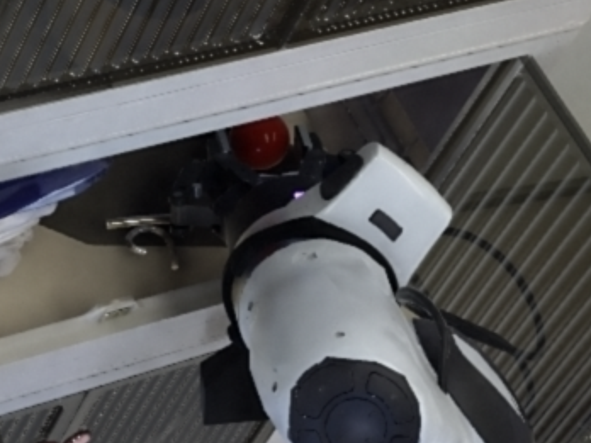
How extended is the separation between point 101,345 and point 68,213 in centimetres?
11.4

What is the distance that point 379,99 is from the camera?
1.765 meters

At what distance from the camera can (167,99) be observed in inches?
55.40

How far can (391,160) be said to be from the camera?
1563 millimetres

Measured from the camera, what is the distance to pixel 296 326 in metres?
1.475

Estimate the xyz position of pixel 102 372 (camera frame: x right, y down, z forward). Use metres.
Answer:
(-0.112, 0.088, 1.661)

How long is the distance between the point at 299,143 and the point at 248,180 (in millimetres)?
79

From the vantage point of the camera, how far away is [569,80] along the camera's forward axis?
231.7cm

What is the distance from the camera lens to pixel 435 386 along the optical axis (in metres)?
1.495

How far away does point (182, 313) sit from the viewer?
1.647 meters

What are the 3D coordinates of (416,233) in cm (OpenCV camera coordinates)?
(6.7, 0.7, 157.7)

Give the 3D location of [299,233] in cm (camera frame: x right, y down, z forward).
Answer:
(0.2, 0.6, 154.7)

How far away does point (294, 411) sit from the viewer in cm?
145.2

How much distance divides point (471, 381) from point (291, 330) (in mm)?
106

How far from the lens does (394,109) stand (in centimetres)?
176.0

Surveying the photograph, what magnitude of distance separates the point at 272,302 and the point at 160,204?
24.4 cm
